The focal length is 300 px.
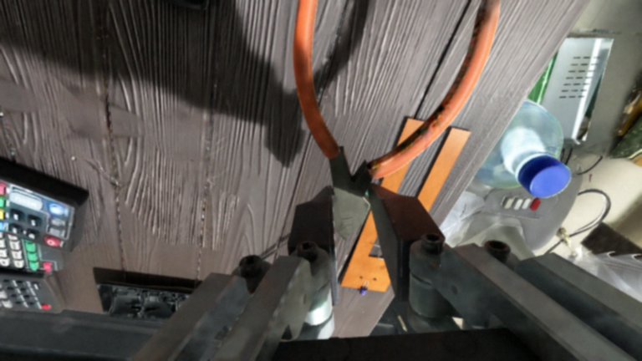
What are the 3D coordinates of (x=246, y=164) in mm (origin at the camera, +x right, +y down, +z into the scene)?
(-47, -10, 190)

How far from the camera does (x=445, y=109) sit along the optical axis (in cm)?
11.2

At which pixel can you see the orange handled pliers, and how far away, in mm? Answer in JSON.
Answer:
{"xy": [482, 36], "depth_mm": 99}

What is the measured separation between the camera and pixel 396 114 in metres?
0.173

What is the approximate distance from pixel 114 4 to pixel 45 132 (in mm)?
90

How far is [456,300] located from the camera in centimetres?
6.0

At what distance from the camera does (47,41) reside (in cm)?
15.0

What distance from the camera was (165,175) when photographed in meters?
0.193

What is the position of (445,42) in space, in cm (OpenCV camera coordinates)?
(6.3, -6.9, 15.2)

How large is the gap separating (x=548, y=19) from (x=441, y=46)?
51 millimetres

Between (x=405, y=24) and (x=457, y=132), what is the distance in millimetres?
68

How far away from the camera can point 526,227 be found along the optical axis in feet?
1.988

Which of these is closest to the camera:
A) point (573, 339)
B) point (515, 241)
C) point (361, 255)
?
point (573, 339)

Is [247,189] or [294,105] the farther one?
[247,189]

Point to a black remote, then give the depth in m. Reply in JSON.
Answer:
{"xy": [17, 295], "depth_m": 0.231}

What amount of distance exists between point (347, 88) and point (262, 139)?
58mm

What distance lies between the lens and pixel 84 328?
0.511 meters

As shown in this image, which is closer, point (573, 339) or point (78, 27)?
point (573, 339)

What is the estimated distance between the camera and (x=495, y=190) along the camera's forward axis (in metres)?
0.558
